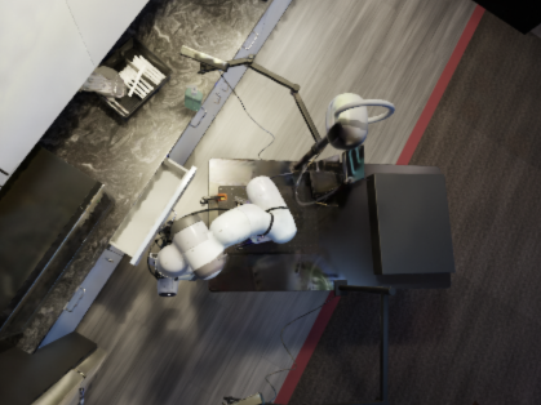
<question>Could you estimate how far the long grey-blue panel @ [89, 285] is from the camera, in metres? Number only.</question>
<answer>2.04</answer>
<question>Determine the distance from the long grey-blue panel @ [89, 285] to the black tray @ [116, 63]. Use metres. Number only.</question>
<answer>1.02</answer>
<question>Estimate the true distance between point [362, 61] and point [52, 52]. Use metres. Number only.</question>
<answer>2.40</answer>
